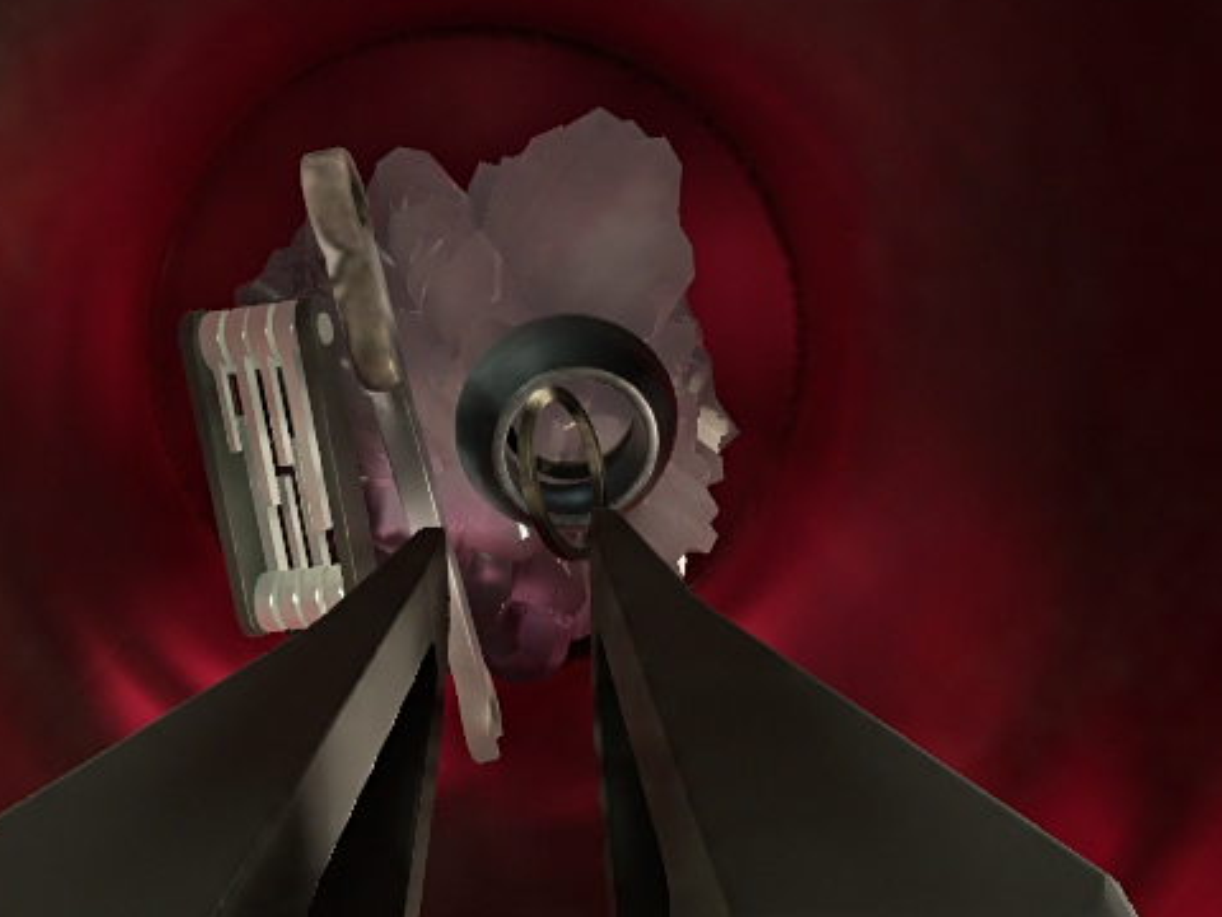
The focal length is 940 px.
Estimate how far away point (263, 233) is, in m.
0.225
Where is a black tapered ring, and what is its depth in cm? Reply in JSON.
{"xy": [479, 416], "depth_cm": 18.1}
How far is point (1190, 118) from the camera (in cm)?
9.0
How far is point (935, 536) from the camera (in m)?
0.181
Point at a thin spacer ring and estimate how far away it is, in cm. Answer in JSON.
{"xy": [551, 546], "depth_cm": 16.6}
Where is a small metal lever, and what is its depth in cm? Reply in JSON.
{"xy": [352, 220], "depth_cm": 17.3}
